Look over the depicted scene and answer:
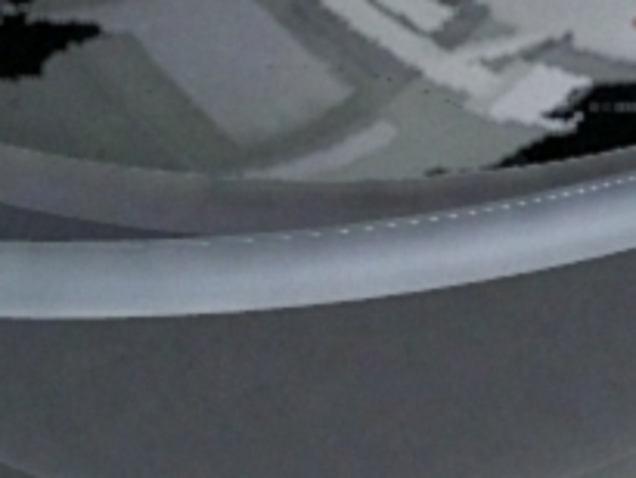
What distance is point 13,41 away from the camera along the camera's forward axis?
300 mm

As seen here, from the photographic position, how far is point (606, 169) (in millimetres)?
202

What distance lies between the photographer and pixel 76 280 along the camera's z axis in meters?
0.181

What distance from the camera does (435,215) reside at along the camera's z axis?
18.5 cm

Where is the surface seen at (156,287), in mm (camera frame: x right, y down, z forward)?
(-11, 3, 181)

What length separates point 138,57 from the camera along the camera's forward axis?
304mm

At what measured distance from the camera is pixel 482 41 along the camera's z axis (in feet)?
1.002

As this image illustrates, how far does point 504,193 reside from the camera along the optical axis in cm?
20.0

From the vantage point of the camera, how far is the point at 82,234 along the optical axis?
0.204 m

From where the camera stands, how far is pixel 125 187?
20.0 cm
